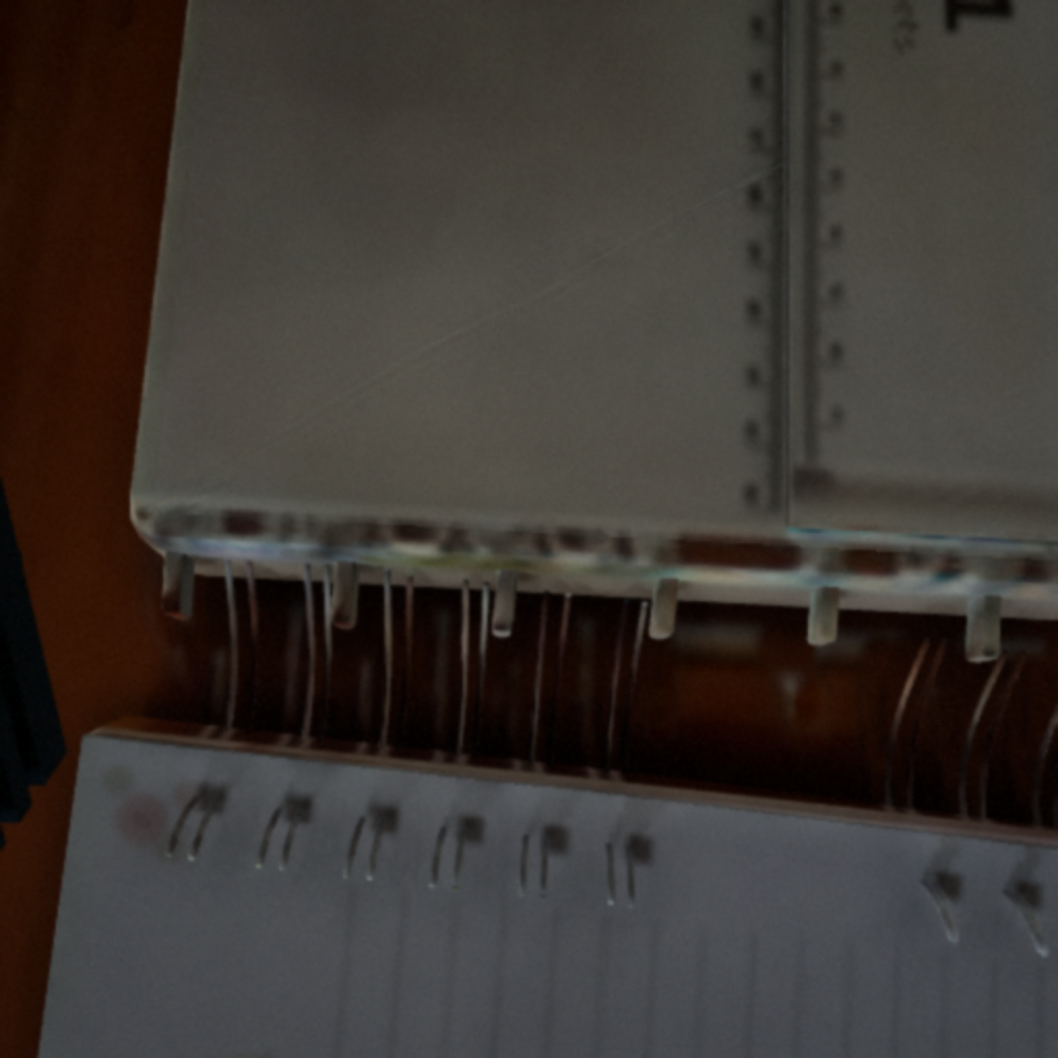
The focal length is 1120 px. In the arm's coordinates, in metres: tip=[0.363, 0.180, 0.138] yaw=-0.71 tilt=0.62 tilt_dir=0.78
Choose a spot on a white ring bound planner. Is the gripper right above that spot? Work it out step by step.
White ring bound planner: pixel (536, 926)
Going straight down, the gripper lands at: (521, 694)
Gap right in the image ≈ 0.001 m
Gap up in the image ≈ -0.037 m
Image right, in the arm's axes = (cos(yaw), sin(yaw)) = (cos(-0.71), sin(-0.71)) = (0.758, -0.652)
Image up, in the arm's axes = (-sin(yaw), cos(yaw)) = (0.652, 0.758)
Move = gap right × image right + gap up × image up = 0.001 × (0.758, -0.652) + (-0.037) × (0.652, 0.758) = (-0.023, -0.029) m
New position = tip + move = (0.363, 0.180) + (-0.023, -0.029) = (0.340, 0.151) m
Length of the move = √((-0.023)² + (-0.029)²) = 0.037 m
Lined up (within 0.02 m)? 0.037 ≥ 0.02, so no
